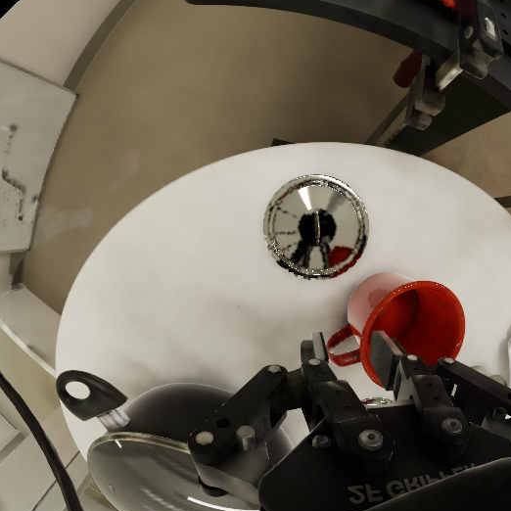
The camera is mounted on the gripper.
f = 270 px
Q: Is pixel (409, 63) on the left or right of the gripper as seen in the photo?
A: right
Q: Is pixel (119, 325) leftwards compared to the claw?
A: Yes
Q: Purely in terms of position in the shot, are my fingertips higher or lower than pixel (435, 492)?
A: Higher
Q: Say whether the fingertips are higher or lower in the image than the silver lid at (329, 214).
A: Lower
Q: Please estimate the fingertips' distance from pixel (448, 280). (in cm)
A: 17
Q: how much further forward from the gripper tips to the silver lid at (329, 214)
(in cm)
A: 10
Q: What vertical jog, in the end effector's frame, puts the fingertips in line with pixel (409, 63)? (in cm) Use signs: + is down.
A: -25
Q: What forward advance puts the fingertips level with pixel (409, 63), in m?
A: 0.08
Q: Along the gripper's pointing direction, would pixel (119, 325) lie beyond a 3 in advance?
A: Yes
